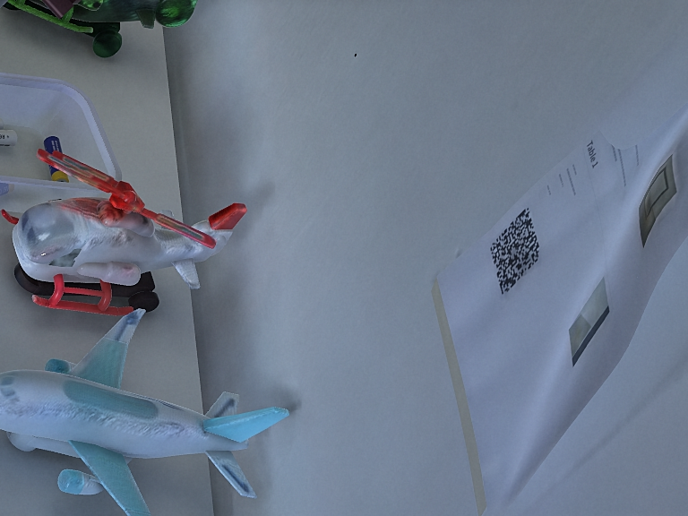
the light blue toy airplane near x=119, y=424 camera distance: 179 cm
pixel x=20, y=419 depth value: 175 cm
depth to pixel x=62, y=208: 190 cm
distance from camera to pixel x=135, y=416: 180 cm
